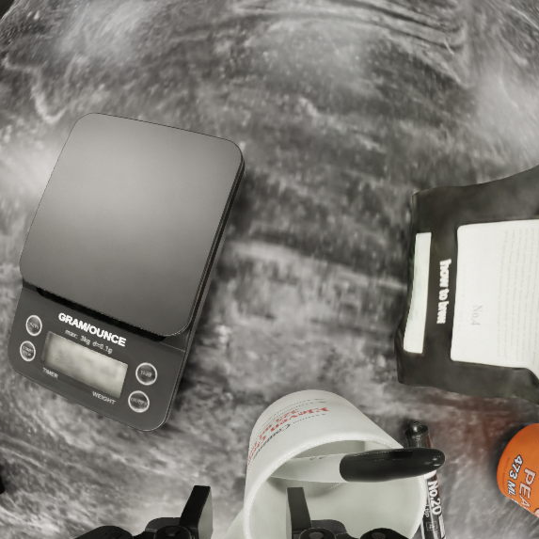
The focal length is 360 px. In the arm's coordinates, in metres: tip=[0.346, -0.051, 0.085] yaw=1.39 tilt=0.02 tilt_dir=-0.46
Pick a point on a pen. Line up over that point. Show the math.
Pen: pixel (302, 467)
Where the gripper would land: (251, 444)
Error right in the image ≈ 0.026 m
Error up in the image ≈ 0.009 m (measured in the arm's xy plane; from this camera angle, the point appears below the landing spot)
Image right, in the arm's axes = (cos(yaw), sin(yaw)) = (cos(1.39), sin(1.39)) = (0.180, 0.984)
Image up, in the arm's axes = (-sin(yaw), cos(yaw)) = (-0.984, 0.180)
Move = error right × image right + error up × image up = 0.026 × (0.180, 0.984) + 0.009 × (-0.984, 0.180) = (-0.004, 0.027) m
Goal = tip + move = (0.346, -0.051) + (-0.004, 0.027) = (0.342, -0.024) m
Length of the move = √((-0.004)² + 0.027²) = 0.027 m
Already lined up (within 0.02 m)? 0.027 ≥ 0.02, so no
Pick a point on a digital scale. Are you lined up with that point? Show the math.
Digital scale: pixel (100, 263)
Where the gripper would land: (251, 444)
Error right in the image ≈ -0.093 m
Error up in the image ≈ 0.116 m
Image right, in the arm's axes = (cos(yaw), sin(yaw)) = (cos(1.39), sin(1.39)) = (0.180, 0.984)
Image up, in the arm's axes = (-sin(yaw), cos(yaw)) = (-0.984, 0.180)
Move = error right × image right + error up × image up = -0.093 × (0.180, 0.984) + 0.116 × (-0.984, 0.180) = (-0.131, -0.071) m
Goal = tip + move = (0.346, -0.051) + (-0.131, -0.071) = (0.215, -0.122) m
Length of the move = √((-0.131)² + (-0.071)²) = 0.149 m
Lined up (within 0.02 m)? 0.149 ≥ 0.02, so no
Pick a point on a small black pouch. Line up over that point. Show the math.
Small black pouch: pixel (513, 273)
Where the gripper would land: (251, 444)
Error right in the image ≈ 0.140 m
Error up in the image ≈ 0.106 m
Image right, in the arm's axes = (cos(yaw), sin(yaw)) = (cos(1.39), sin(1.39)) = (0.180, 0.984)
Image up, in the arm's axes = (-sin(yaw), cos(yaw)) = (-0.984, 0.180)
Move = error right × image right + error up × image up = 0.140 × (0.180, 0.984) + 0.106 × (-0.984, 0.180) = (-0.079, 0.157) m
Goal = tip + move = (0.346, -0.051) + (-0.079, 0.157) = (0.267, 0.106) m
Length of the move = √((-0.079)² + 0.157²) = 0.176 m
Already lined up (within 0.02 m)? 0.176 ≥ 0.02, so no
